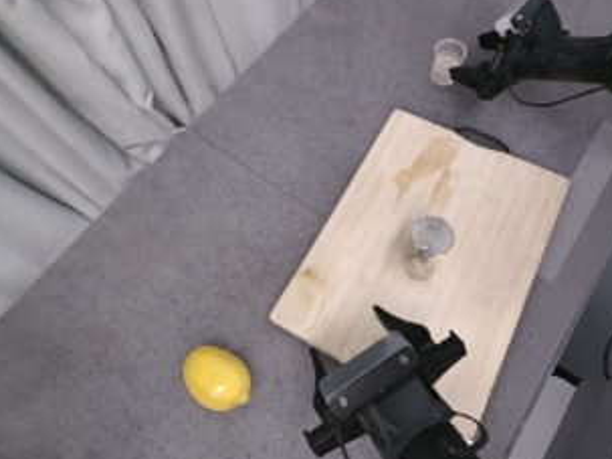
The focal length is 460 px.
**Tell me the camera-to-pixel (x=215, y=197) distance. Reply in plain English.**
The camera is 69 centimetres from pixel (x=215, y=197).

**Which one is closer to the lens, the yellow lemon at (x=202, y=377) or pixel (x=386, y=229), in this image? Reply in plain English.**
Going with the yellow lemon at (x=202, y=377).

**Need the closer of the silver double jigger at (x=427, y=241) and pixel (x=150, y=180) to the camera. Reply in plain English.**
The closer one is the silver double jigger at (x=427, y=241).

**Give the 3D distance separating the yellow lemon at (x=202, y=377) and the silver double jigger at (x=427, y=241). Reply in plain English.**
Close to 31 centimetres.

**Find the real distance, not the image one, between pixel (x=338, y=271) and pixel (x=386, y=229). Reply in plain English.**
My estimate is 9 centimetres.

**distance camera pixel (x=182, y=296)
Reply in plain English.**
64 centimetres, roughly.

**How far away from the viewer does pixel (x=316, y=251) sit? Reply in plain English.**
63 centimetres or so.

